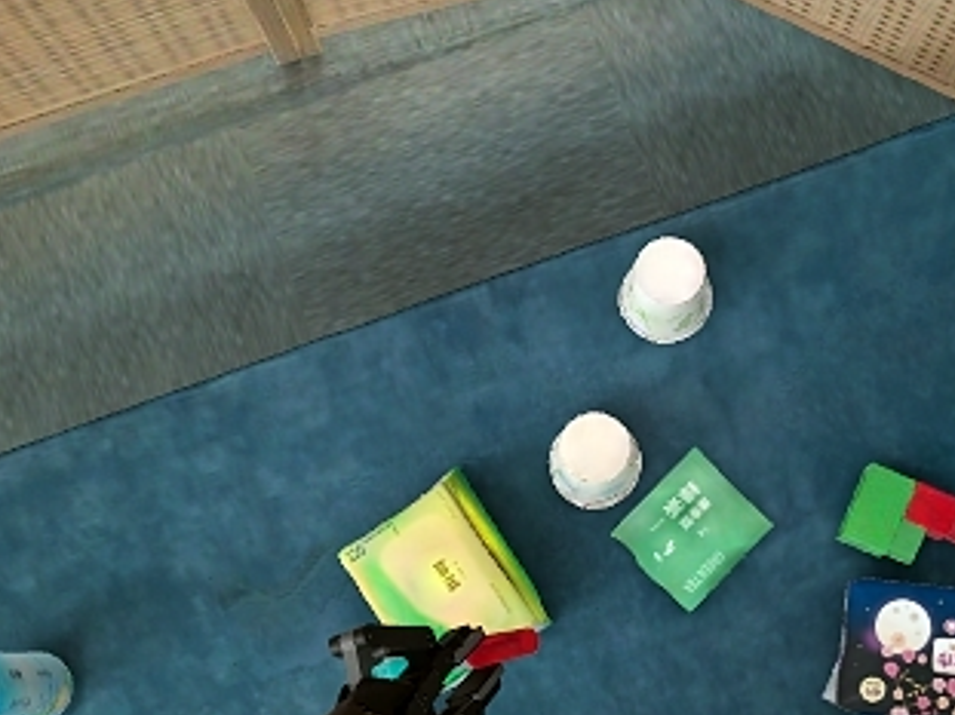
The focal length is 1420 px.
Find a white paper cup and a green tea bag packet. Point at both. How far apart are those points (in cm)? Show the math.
White paper cup: pixel (600, 471), depth ≈ 105.3 cm
Green tea bag packet: pixel (670, 544), depth ≈ 111.7 cm
Difference in the image plane ≈ 7.9 cm
Depth difference = 111.7 − 105.3 = 6.4 cm
Distance = √(difference in the image plane² + depth difference²) = √(7.9² + 6.4²) = 10.2 cm
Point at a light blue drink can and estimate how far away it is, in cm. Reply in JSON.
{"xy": [16, 695], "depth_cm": 99.7}
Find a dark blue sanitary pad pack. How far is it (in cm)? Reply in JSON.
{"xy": [931, 673], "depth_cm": 106.1}
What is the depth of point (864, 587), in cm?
107.3
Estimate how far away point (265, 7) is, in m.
1.80
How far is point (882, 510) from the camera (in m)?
1.10
